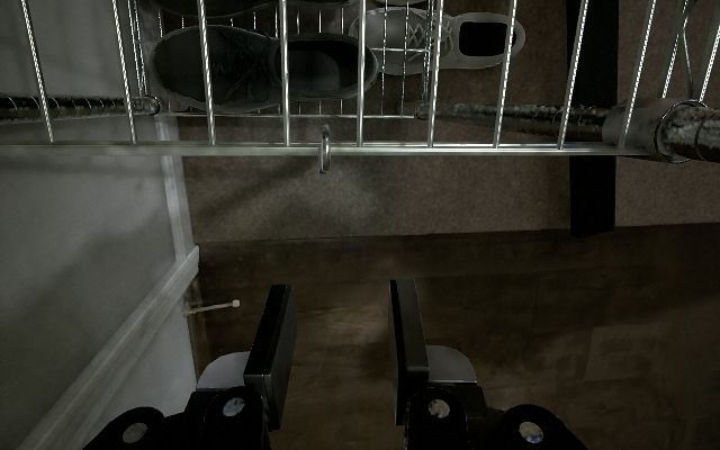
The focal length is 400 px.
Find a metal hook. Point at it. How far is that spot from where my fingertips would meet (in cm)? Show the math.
Where the fingertips would meet: pixel (344, 306), depth ~ 13.1 cm
Metal hook: pixel (326, 160), depth ~ 16.2 cm
Ahead = object depth - fingertip depth = 16.2 - 13.1 = 3.1 cm
Right of the fingertips ~ -0.8 cm
Down from the fingertips ~ -5.3 cm
Straight-line distance = sqrt(ahead**2 + right**2 + down**2) = sqrt(3.1**2 + (-0.8)**2 + (-5.3)**2) = 6.2 cm
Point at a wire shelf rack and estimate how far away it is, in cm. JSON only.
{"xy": [690, 137], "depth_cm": 16.3}
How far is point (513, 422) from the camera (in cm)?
8.1
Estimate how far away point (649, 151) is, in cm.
18.2
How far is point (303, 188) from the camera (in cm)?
75.3
